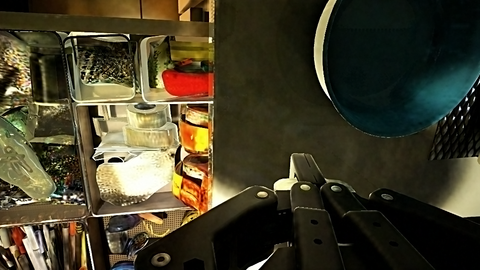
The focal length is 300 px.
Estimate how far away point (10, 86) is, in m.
0.314
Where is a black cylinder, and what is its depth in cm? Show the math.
Pixel: (43, 63)
Edge pixels: (43, 43), (51, 105)
Size in the image = √((51 - 43)² + (105 - 43)²) = 63 px
Actual size ≈ 6.7 cm
Distance from the camera = focal length × actual size / size in the image = 300 × 6.7 / 63 = 31.9 cm
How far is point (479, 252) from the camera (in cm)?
9.2
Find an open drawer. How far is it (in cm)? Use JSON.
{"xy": [137, 32], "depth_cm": 24.4}
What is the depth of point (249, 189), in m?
0.120
